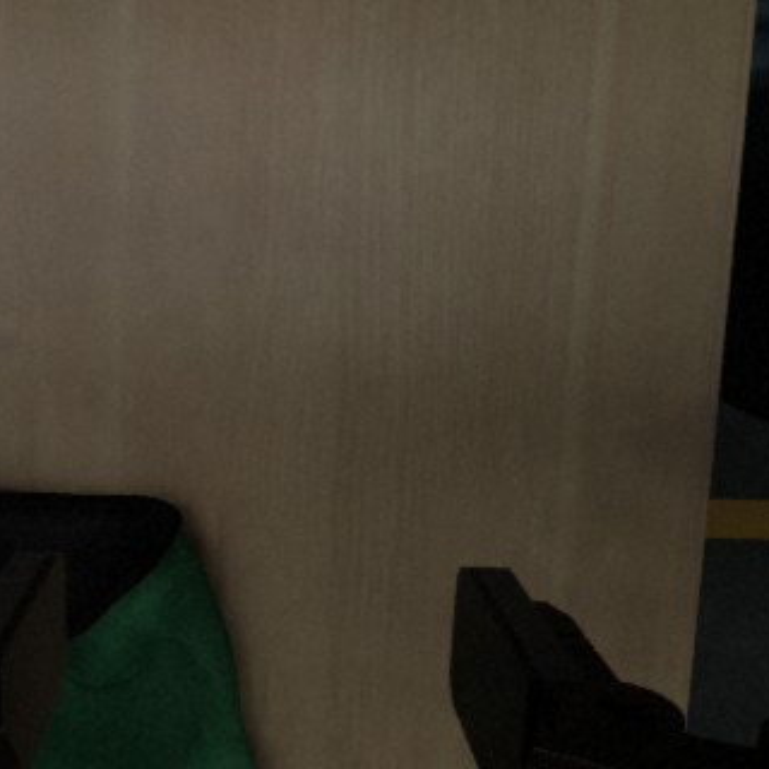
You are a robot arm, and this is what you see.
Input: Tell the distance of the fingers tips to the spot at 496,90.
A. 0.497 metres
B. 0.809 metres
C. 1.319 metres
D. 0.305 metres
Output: D.
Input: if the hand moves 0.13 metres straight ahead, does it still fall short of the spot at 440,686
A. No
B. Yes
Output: B.
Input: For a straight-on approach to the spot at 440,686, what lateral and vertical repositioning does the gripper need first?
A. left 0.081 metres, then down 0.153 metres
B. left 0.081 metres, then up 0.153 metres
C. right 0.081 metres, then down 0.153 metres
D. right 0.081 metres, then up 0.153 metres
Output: C.
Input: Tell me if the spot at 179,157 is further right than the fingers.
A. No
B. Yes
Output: A.
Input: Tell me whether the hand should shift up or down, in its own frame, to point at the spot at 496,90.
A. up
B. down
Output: A.
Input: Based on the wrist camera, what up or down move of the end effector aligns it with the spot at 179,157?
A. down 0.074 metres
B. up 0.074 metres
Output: B.
